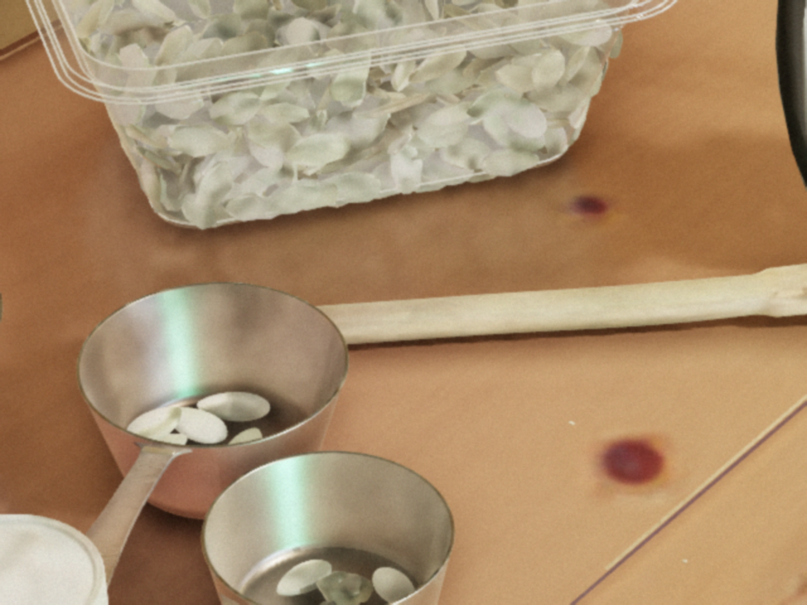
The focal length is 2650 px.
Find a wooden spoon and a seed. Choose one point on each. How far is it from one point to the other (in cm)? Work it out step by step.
Wooden spoon: at (731, 300), depth ≈ 74.6 cm
Seed: at (199, 430), depth ≈ 70.9 cm
Difference across the image ≈ 15.1 cm
Depth difference = 74.6 - 70.9 = 3.7 cm
Total distance = √(difference across the image² + depth difference²) = √(15.1² + 3.7²) = 15.5 cm
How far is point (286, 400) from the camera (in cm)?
72.0
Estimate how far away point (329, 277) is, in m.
0.776
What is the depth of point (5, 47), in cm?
88.5
